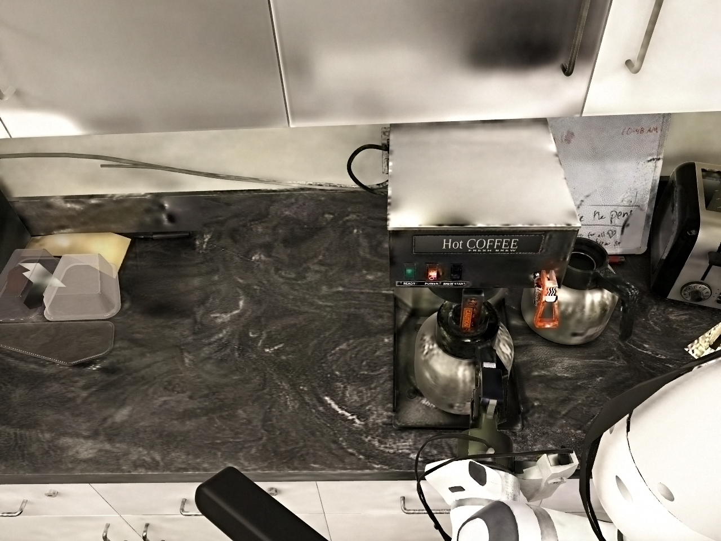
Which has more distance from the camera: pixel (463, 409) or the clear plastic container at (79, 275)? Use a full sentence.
For the clear plastic container at (79, 275) versus pixel (463, 409), the deeper object is the clear plastic container at (79, 275).
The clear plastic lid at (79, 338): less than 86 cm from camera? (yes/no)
No
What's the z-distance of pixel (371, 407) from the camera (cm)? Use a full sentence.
Pixel (371, 407) sits 96.7 cm from the camera.
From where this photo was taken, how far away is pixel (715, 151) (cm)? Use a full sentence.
Pixel (715, 151) is at a depth of 116.0 cm.
